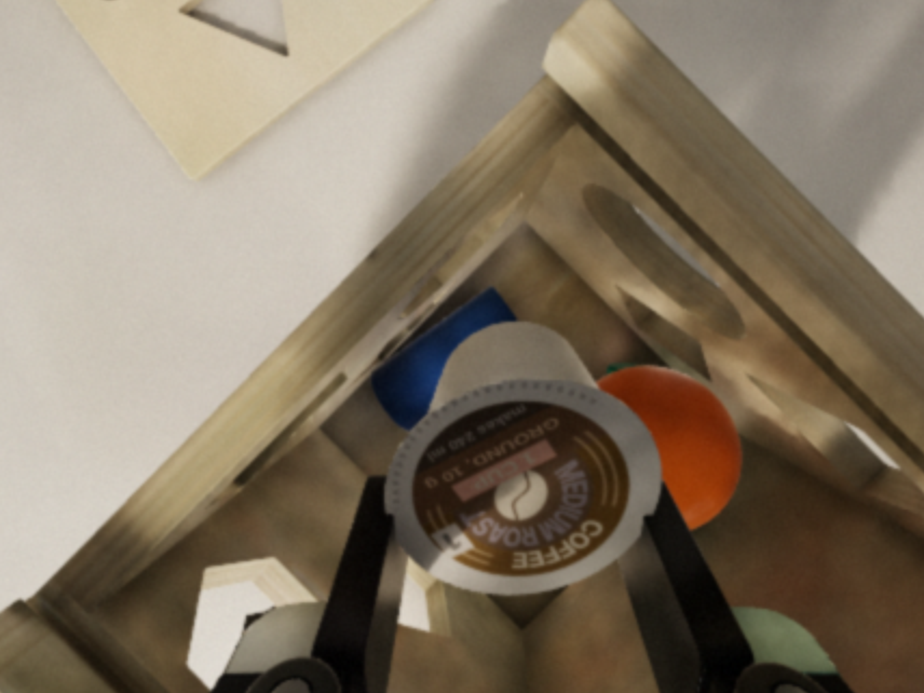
Where does the wooden sorter lid board at 162,59 sit relative to the end effector, in its frame, along all three axes? Answer: left 13.9 centimetres, then up 10.1 centimetres, then forward 14.4 centimetres
